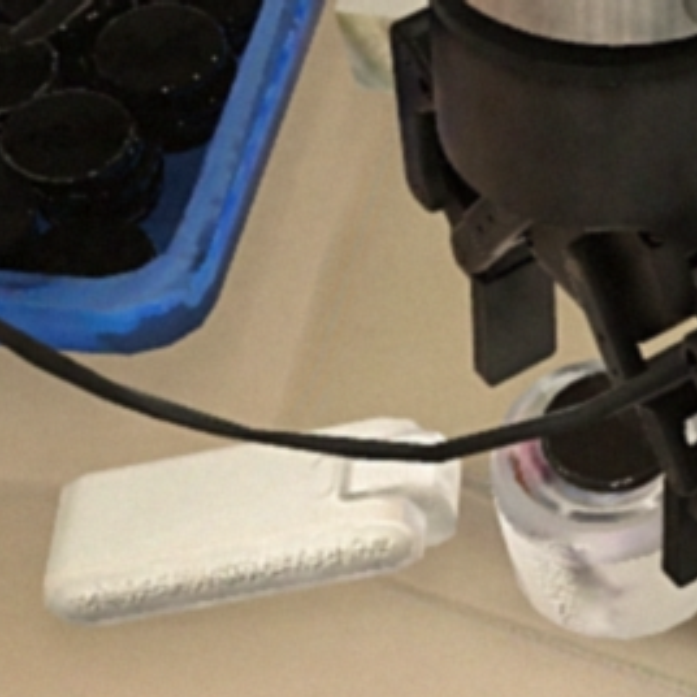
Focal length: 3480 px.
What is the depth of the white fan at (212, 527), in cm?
89.1
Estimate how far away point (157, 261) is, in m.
0.915
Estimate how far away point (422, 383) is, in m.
0.946
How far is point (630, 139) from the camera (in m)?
0.737
